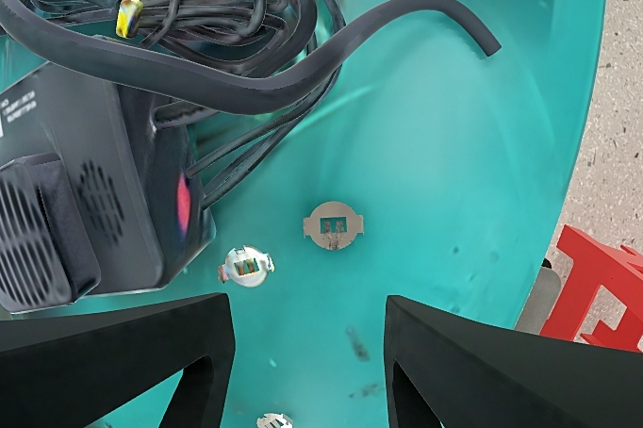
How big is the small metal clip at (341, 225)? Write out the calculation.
Real span ~ 2.1 cm
Opposite edges: (303, 225), (363, 225)
Apparent span = 363 - 303 = 60 px
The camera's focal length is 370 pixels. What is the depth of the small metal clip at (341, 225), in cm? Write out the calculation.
Depth = focal length * real span / apparent span = 370 * 2.1 / 60 = 12.9 cm
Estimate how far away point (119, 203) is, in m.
0.086
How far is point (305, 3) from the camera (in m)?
0.103
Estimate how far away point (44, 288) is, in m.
0.078
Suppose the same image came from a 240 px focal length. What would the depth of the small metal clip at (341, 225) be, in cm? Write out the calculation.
Depth = focal length * real span / apparent span = 240 * 2.1 / 60 = 8.4 cm
